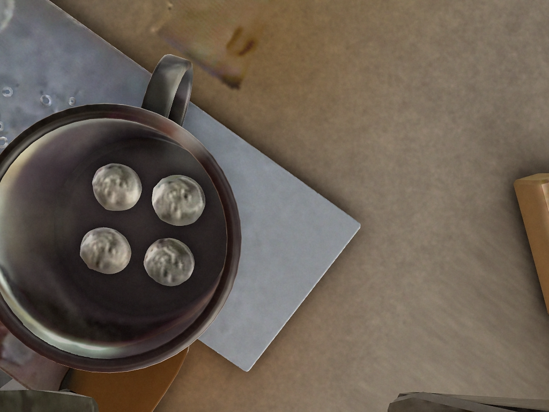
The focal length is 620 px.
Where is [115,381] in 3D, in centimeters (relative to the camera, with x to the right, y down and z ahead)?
(-6.6, 7.3, 25.6)

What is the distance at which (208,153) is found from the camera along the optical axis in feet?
0.614

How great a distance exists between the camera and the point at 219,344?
0.827 ft

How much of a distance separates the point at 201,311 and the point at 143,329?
0.039 m

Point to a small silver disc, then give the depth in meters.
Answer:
(168, 195), 0.238 meters

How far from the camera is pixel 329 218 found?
252 millimetres

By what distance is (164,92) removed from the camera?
19.6cm

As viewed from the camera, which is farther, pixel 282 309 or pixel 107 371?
pixel 282 309

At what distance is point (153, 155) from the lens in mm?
247

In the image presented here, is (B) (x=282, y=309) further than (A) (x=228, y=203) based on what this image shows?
Yes

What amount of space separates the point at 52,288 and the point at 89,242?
24mm

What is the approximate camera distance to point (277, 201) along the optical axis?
0.825 feet

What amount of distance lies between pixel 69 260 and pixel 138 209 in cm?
3.4

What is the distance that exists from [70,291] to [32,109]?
74 mm

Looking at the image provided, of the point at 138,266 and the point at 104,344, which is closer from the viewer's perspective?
the point at 104,344

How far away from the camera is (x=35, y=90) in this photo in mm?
248

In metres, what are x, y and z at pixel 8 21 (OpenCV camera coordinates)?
(-0.106, -0.074, 0.247)

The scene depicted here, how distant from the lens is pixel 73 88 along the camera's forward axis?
0.248 metres
